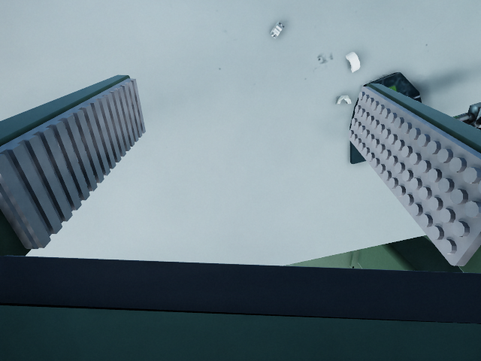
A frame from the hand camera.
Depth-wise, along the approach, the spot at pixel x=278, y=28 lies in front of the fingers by 20.8 cm.
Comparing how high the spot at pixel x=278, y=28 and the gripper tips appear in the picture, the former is higher.
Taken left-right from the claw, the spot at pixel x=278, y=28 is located 3.4 cm right.
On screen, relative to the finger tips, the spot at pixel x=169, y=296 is lower.
